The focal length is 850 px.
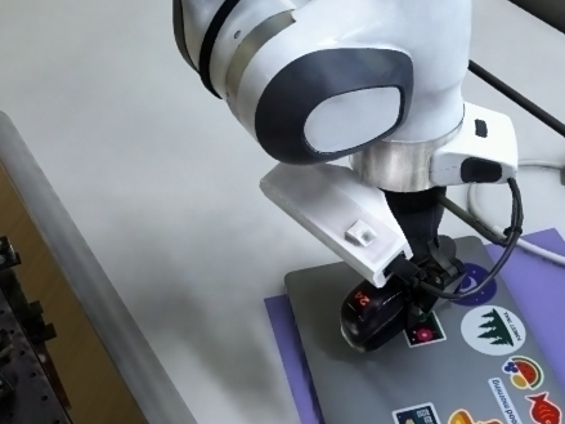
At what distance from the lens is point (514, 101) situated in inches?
43.99

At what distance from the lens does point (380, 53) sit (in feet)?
1.768

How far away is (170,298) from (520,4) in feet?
2.395

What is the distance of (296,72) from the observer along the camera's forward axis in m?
0.522

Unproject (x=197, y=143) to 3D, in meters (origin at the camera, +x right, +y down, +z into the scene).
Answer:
(-0.104, -0.085, 1.064)

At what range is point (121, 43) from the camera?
1.253 metres

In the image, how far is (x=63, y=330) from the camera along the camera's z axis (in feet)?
5.934

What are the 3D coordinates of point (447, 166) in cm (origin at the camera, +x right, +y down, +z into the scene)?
(12.2, -3.3, 62.5)

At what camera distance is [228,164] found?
3.378ft

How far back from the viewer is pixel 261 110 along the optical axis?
53.4 cm

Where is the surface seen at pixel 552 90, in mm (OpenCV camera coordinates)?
(357, -160, 1101)

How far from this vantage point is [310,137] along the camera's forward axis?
54.2cm

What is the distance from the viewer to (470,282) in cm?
83.8
